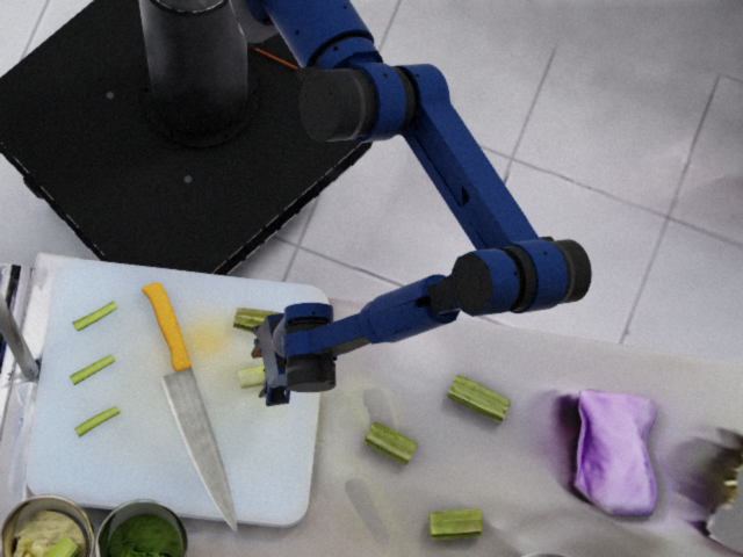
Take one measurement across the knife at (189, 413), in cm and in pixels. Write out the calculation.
Real size ≈ 34.3 cm
Endpoints: (147, 284), (223, 517)
Size in the image = √((223 − 147)² + (517 − 284)²) = 245 px
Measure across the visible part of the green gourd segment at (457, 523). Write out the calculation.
Real size ≈ 7.2 cm
Endpoints: (429, 526), (481, 522)
Size in the image = √((481 − 429)² + (526 − 522)²) = 52 px
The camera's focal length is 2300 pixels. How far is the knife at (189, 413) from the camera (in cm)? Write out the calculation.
Depth = focal length × real size / size in the image = 2300 × 34.3 / 245 = 322.0 cm
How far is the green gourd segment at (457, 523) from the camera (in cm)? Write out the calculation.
Depth = focal length × real size / size in the image = 2300 × 7.2 / 52 = 318.5 cm
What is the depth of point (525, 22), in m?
4.311
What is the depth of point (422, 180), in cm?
423.1
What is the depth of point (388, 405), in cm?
326.8
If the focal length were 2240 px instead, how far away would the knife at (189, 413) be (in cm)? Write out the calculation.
Depth = focal length × real size / size in the image = 2240 × 34.3 / 245 = 313.6 cm
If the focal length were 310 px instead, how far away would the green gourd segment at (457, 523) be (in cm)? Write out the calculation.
Depth = focal length × real size / size in the image = 310 × 7.2 / 52 = 42.9 cm
